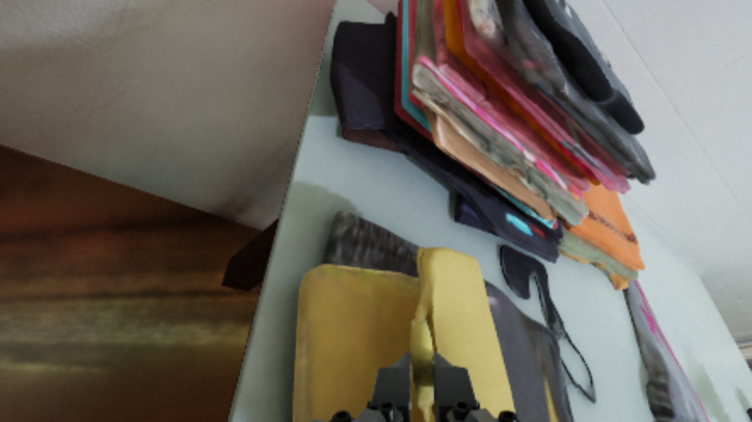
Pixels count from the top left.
Give the distance from the end effector fingertips to the folded dark navy garment at pixel (485, 206).
=> 24.8 centimeters
